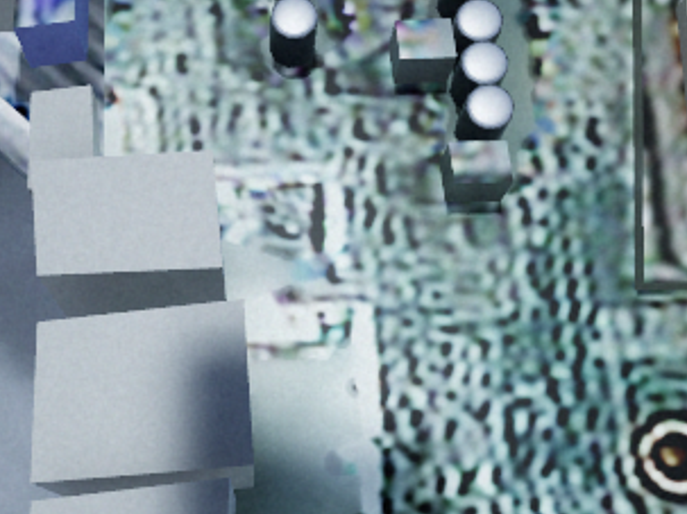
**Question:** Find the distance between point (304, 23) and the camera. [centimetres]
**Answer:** 15.7 cm

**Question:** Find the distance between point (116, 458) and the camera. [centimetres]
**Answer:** 11.7 cm

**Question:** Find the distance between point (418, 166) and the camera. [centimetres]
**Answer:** 16.2 cm

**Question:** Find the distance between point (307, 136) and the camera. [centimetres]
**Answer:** 16.2 cm

